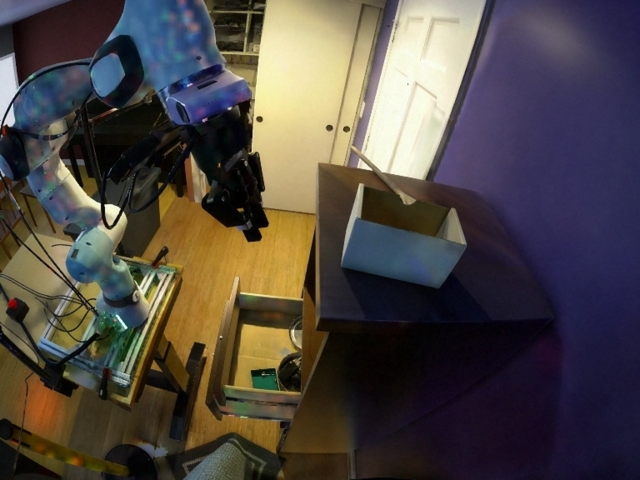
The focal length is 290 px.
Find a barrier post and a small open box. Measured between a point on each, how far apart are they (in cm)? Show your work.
Barrier post: pixel (132, 464), depth ≈ 99.9 cm
Small open box: pixel (395, 247), depth ≈ 34.2 cm
Gap across the image ≈ 161.9 cm
Depth gap = 99.9 - 34.2 = 65.7 cm
Total distance = √(gap across the image² + depth gap²) = √(161.9² + 65.7²) = 174.7 cm
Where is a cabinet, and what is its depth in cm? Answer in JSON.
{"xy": [397, 366], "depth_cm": 43.2}
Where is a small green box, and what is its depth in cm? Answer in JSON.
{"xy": [257, 384], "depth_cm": 70.0}
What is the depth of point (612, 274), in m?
0.280
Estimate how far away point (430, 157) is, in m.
0.943
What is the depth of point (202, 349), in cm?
154.3
